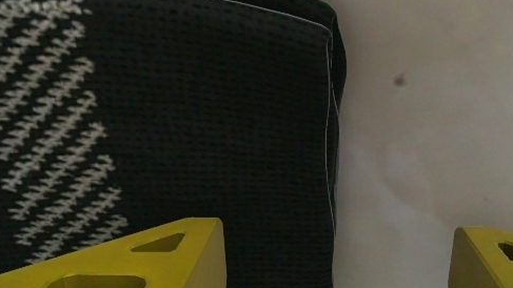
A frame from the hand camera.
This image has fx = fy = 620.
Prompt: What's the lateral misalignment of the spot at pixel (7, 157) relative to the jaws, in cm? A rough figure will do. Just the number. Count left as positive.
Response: 5

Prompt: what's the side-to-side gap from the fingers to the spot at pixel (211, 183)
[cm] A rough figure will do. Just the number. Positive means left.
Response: 2

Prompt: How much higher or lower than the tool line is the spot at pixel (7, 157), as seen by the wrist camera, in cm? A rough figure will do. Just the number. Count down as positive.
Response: -1

